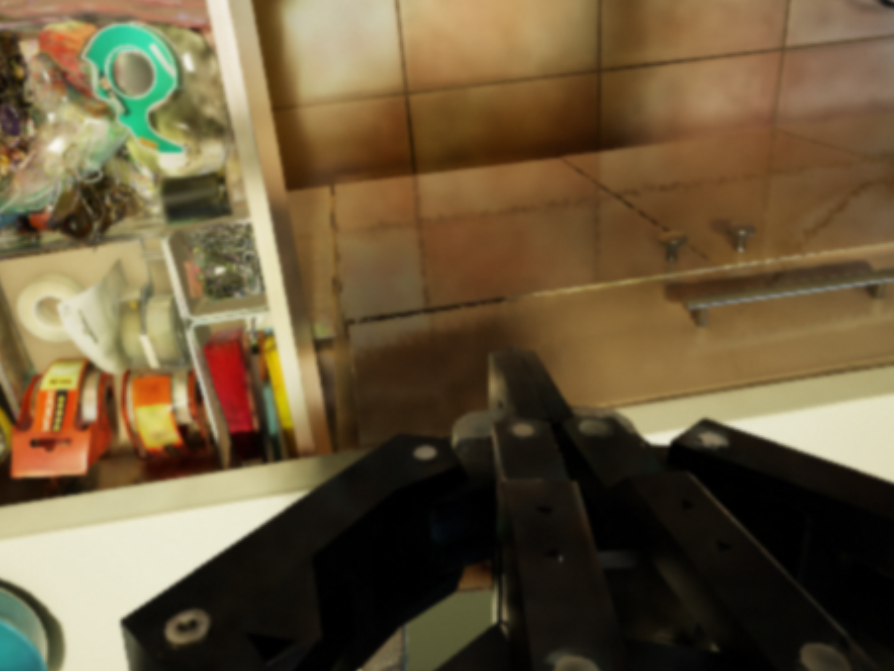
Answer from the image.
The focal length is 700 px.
Should the TCP slide left or right to align with the black cylinder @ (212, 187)? Format: JSON
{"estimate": "left"}
Point (127, 32) relative to the end effector axis, up/down, as seen from the wrist camera (cm)? A rough figure will do. Format: JSON Positive means up.
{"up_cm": 9}
My fingers vs point (127, 32): how far apart, left to right (cm)? A rough figure will do. Format: JSON Positive means left.
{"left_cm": 19}
